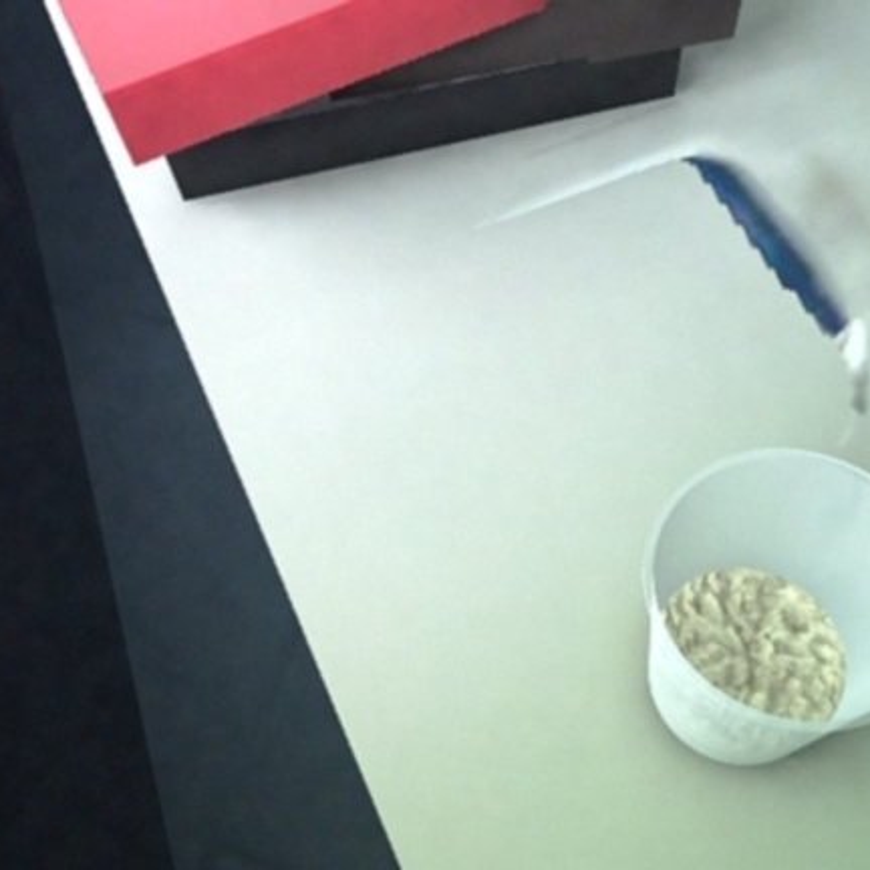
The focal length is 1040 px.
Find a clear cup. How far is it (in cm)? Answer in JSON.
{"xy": [764, 566], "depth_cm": 34.6}
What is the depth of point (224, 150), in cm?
45.9
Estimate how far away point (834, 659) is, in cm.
33.0
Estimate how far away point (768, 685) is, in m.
0.326
